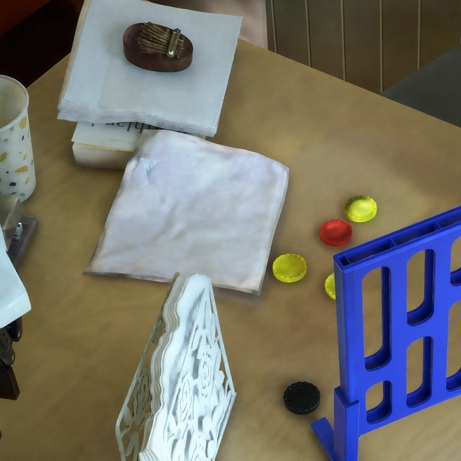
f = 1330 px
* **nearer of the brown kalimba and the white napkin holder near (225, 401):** The white napkin holder
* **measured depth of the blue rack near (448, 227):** 0.914 m
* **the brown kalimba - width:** 0.073 m
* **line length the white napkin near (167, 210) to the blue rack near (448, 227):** 0.425 m
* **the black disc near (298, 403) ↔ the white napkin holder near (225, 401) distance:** 0.062 m
